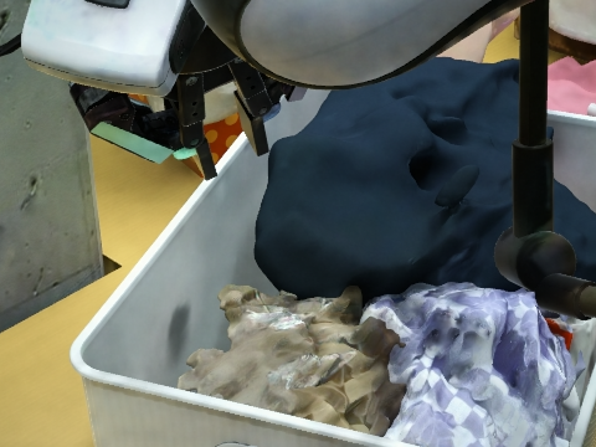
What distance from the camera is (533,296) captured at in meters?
0.937

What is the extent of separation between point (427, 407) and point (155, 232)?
397 mm

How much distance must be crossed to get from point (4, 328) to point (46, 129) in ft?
0.542

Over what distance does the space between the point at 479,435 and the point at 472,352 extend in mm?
54

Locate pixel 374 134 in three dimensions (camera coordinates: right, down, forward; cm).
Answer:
(5.2, -6.1, 99.2)

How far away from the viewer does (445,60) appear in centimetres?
107.2

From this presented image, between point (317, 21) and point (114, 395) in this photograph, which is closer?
point (317, 21)

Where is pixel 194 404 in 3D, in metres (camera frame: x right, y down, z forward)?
(-0.057, 0.099, 0.797)

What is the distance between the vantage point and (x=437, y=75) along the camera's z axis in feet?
3.477

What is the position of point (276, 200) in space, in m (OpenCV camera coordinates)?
(-0.014, -0.015, 0.958)

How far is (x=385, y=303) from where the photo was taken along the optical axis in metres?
0.941

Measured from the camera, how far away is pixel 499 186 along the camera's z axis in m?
0.985

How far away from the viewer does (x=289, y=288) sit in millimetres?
950

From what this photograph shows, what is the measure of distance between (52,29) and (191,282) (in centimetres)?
41.3

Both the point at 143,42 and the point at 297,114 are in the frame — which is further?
the point at 297,114

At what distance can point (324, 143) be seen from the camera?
38.03 inches

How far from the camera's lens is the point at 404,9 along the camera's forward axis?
46.2 centimetres

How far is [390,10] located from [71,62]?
169mm

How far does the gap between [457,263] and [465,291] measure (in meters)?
0.018

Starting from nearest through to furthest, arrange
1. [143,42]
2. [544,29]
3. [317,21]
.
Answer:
1. [317,21]
2. [143,42]
3. [544,29]

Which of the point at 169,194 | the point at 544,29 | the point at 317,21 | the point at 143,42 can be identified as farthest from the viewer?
the point at 169,194

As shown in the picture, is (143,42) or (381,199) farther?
(381,199)

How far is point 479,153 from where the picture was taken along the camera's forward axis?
1006mm
